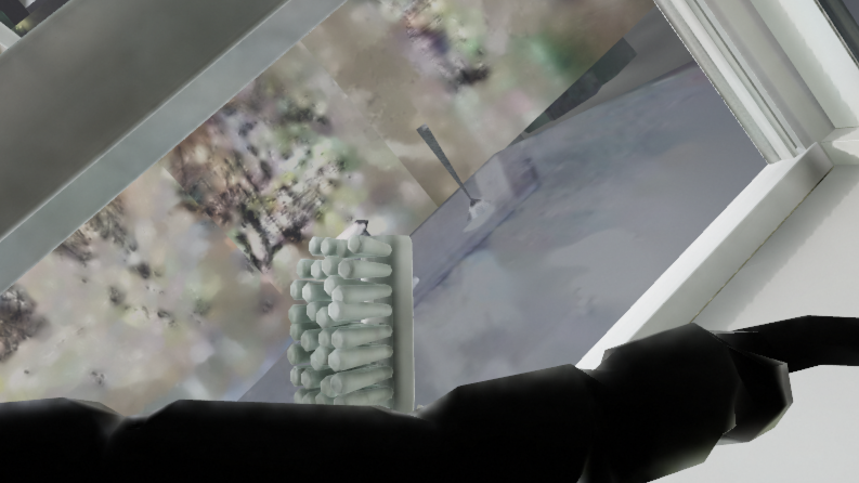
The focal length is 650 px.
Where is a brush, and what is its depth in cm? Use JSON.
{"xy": [349, 352], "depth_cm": 18.5}
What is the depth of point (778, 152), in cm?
46.5
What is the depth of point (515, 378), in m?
0.053
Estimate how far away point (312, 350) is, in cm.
19.9
